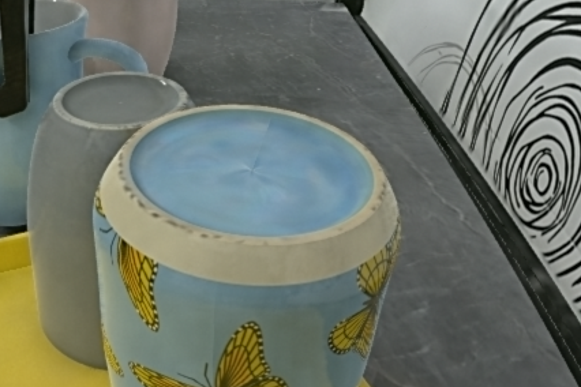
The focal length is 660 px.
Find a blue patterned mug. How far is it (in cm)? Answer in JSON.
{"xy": [259, 286], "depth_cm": 14.7}
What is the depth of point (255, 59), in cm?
53.3
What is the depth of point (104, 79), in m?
0.238
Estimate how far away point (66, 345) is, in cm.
25.8
